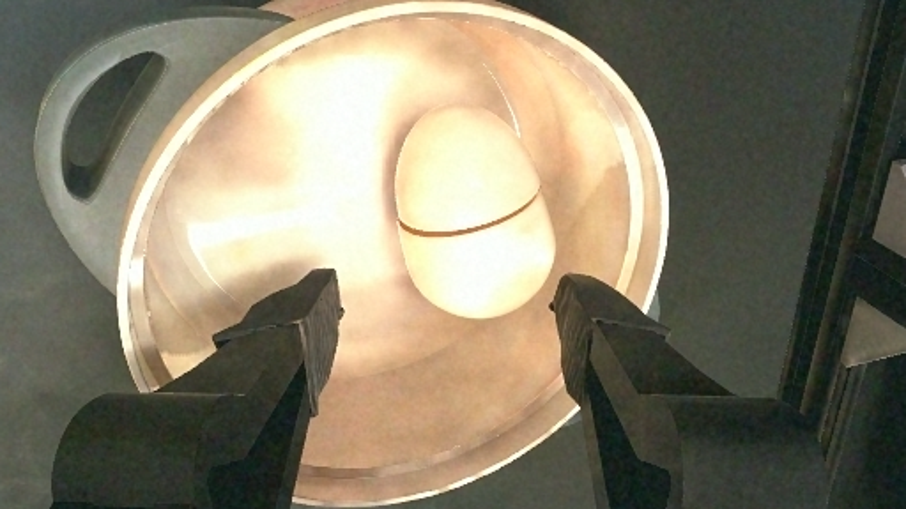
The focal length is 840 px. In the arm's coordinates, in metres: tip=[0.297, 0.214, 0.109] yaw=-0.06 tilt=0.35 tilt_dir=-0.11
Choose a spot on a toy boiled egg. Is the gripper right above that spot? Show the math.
Toy boiled egg: pixel (508, 267)
Going straight down, the gripper lands at: (426, 260)
Offset right in the image: about 0.017 m
Offset up in the image: about 0.000 m
Image right, in the arm's axes = (cos(yaw), sin(yaw)) = (cos(-0.06), sin(-0.06)) = (0.998, -0.060)
Image up, in the arm's axes = (-sin(yaw), cos(yaw)) = (0.060, 0.998)
Move = offset right * image right + offset up * image up = 0.017 * (0.998, -0.060) + 0.000 * (0.060, 0.998) = (0.017, -0.001) m
Goal = tip + move = (0.297, 0.214) + (0.017, -0.001) = (0.314, 0.213) m
Distance to move = sqrt(0.017^2 + (-0.001)^2) = 0.017 m
Lined up (within 0.02 m)? 0.017 < 0.02, so yes
